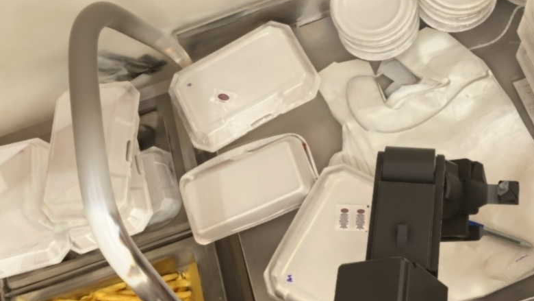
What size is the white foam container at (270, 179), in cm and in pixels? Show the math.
Real size: about 21.2 cm
Edges: (185, 209), (313, 161)
Size in pixels = sqrt((313 - 185)^2 + (209 - 161)^2) = 137 px
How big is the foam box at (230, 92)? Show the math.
Real size: about 22.9 cm
Edges: (181, 119), (304, 52)
Size in pixels = sqrt((304 - 181)^2 + (119 - 52)^2) = 140 px
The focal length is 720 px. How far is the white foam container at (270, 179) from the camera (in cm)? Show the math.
Distance from the camera = focal length * real size / size in pixels = 720 * 21.2 / 137 = 111.4 cm
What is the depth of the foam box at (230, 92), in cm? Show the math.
Distance from the camera = focal length * real size / size in pixels = 720 * 22.9 / 140 = 117.8 cm
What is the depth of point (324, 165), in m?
1.187
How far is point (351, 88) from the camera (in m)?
1.189
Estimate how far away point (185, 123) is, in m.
1.178
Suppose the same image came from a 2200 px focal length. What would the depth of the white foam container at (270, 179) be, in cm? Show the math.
Distance from the camera = focal length * real size / size in pixels = 2200 * 21.2 / 137 = 340.4 cm
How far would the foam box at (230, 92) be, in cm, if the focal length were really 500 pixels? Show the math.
Distance from the camera = focal length * real size / size in pixels = 500 * 22.9 / 140 = 81.8 cm
